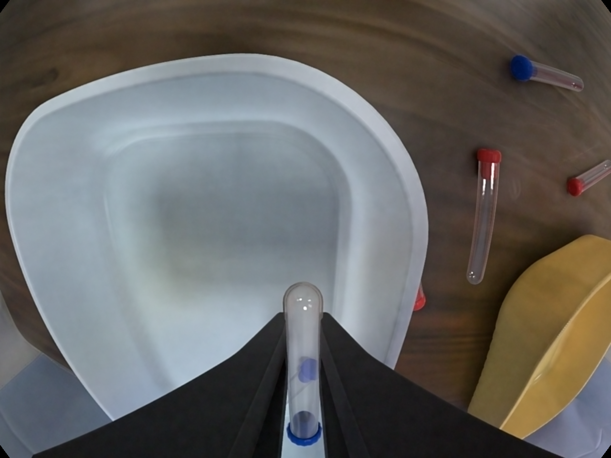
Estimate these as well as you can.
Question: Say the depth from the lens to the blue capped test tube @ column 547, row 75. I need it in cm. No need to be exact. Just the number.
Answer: 8

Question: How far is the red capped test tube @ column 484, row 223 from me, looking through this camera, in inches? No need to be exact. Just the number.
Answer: 5

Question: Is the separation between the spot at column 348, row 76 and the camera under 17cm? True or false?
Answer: true

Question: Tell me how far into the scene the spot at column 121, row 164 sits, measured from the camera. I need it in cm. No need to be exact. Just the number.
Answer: 11

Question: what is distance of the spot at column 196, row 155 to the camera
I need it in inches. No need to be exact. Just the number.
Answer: 4

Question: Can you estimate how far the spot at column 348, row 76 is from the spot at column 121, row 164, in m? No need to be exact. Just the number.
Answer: 0.13

